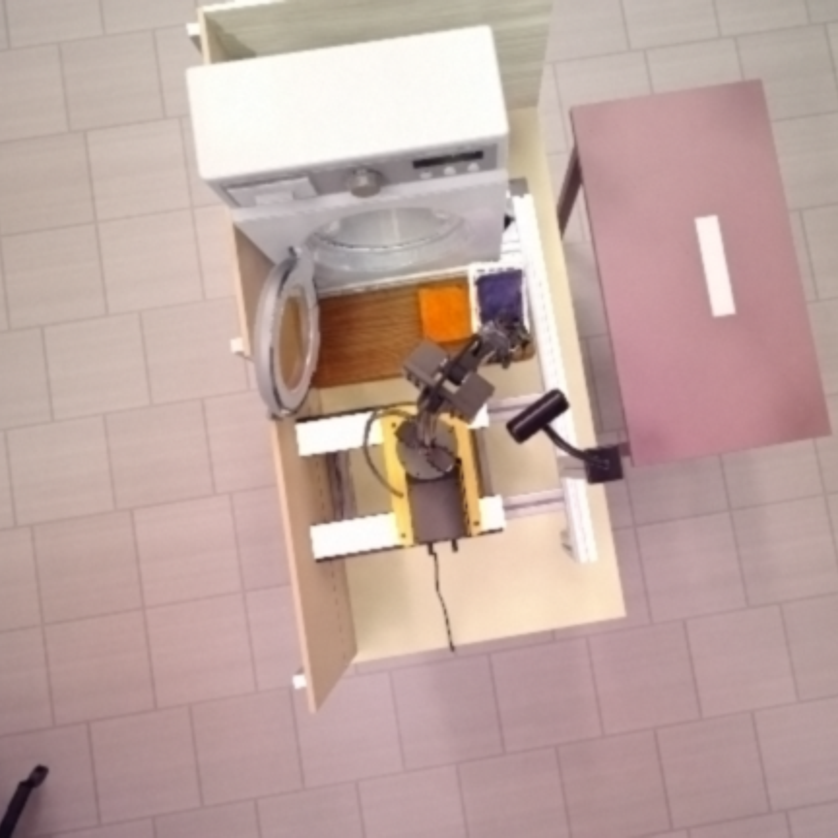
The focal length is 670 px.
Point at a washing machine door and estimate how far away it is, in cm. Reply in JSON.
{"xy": [290, 313], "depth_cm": 100.9}
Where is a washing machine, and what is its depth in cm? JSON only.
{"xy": [441, 117], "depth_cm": 80.1}
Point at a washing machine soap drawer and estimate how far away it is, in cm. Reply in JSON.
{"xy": [258, 198], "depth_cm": 84.0}
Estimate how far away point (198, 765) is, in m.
2.023
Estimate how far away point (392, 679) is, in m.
2.052
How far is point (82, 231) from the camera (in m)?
2.137
